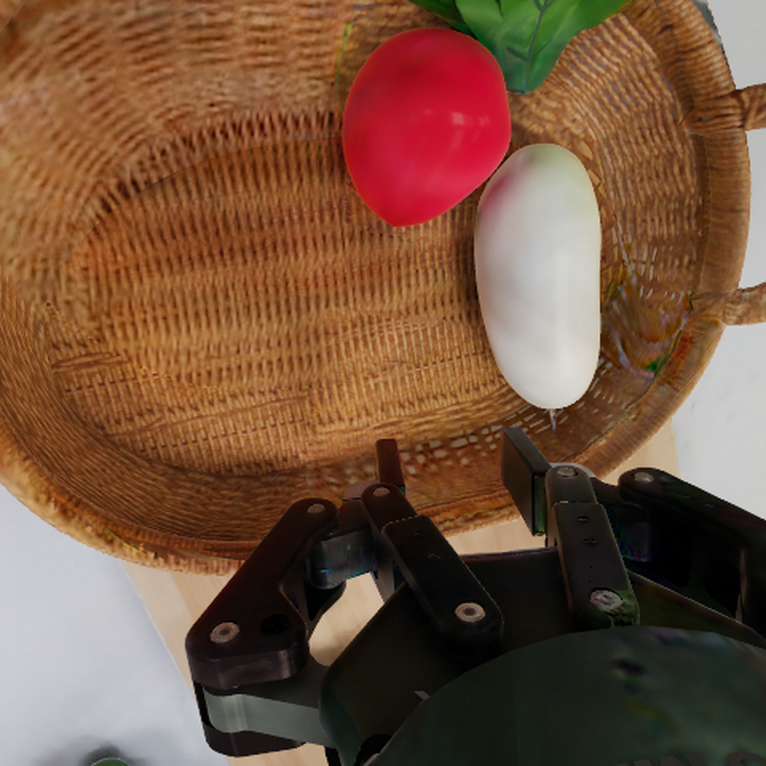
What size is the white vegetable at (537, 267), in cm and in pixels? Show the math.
Actual span ≈ 13.0 cm
Opposite edges: (537, 143), (537, 406)
Span in pixels = 406 - 143 = 263 px
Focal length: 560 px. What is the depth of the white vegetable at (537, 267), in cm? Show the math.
Distance from the camera = focal length * actual span / span in pixels = 560 * 13.0 / 263 = 27.7 cm
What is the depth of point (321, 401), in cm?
31.2
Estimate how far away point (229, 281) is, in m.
0.28
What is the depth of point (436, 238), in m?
0.31
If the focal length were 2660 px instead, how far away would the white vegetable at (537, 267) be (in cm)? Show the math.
Distance from the camera = focal length * actual span / span in pixels = 2660 * 13.0 / 263 = 131.5 cm
